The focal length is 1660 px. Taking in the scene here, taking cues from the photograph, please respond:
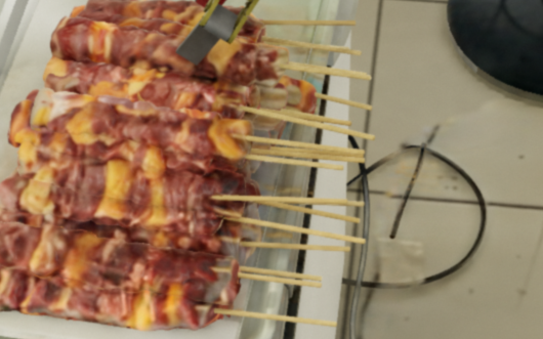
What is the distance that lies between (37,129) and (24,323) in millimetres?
174

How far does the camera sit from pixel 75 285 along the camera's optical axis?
1457 millimetres

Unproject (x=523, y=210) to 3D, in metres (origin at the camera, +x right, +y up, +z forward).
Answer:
(0.423, -0.069, 2.812)

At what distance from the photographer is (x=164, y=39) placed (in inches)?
60.37

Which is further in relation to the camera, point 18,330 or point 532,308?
point 532,308

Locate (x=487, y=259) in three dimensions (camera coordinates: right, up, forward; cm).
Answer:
(35.5, -14.8, 274.7)

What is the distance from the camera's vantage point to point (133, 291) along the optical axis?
1445mm

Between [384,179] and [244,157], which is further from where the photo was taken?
[384,179]

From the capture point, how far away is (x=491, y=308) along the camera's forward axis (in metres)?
2.69

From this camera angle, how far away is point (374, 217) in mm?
2805

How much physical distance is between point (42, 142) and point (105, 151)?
0.06 meters

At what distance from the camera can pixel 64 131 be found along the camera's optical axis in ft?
4.85

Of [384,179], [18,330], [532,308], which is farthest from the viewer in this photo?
[384,179]

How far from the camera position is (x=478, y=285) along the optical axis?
2715 millimetres

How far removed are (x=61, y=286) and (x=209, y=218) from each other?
143 millimetres

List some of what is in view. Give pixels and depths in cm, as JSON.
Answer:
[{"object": "red meat skewer", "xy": [112, 42], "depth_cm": 153.1}]

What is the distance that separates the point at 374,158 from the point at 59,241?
4.840 feet

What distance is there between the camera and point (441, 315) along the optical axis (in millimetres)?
2677
